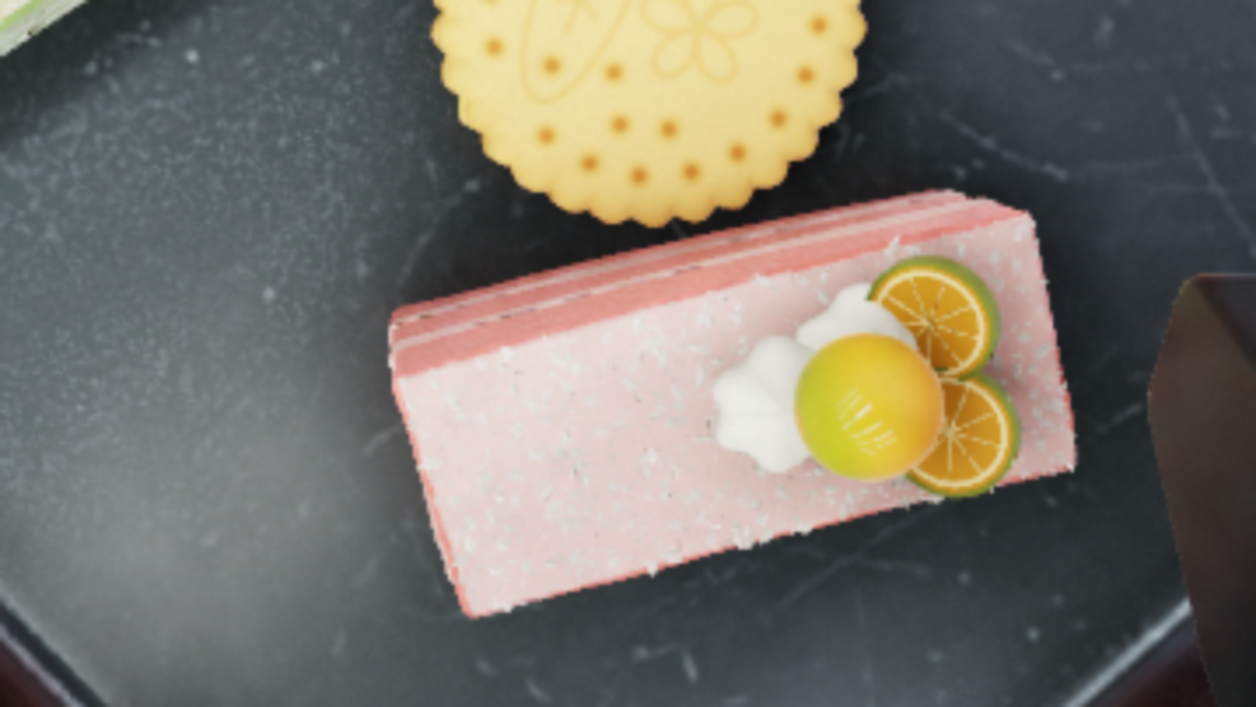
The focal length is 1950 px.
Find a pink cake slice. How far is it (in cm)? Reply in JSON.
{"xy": [683, 362], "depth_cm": 19.5}
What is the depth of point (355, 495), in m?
0.225
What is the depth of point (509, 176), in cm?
22.4
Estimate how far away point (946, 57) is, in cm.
22.7
